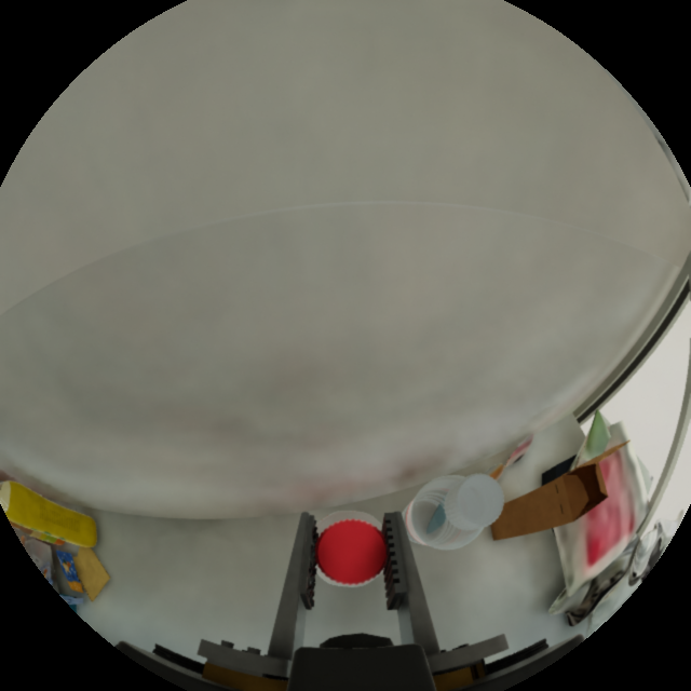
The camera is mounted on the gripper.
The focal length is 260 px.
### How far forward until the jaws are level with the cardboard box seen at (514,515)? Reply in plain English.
In the gripper's forward direction, the gap from the tips to the cardboard box measures 3.1in.

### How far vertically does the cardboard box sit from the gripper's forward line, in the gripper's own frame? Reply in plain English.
In the gripper's frame, the cardboard box sits relative to its pointing line, up or down, at 5.7in down.

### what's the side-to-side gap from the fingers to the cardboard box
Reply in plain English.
The lateral shift required before the jaws line up with the cardboard box is 7.6in to the right.

